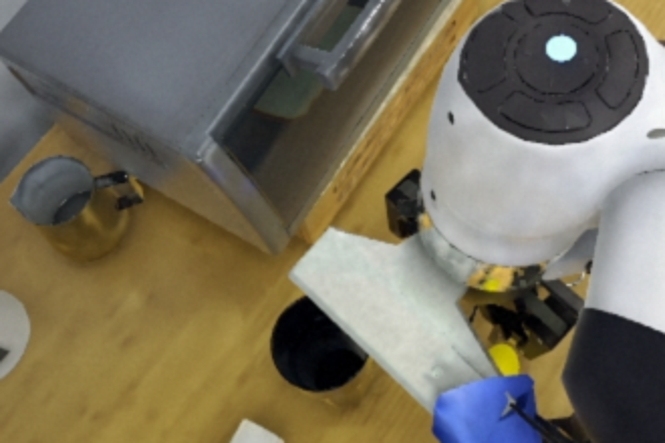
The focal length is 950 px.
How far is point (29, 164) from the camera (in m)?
0.937
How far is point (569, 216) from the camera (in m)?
0.400
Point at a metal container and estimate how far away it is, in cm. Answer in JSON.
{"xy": [83, 228], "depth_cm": 84.1}
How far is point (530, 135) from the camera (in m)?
0.347
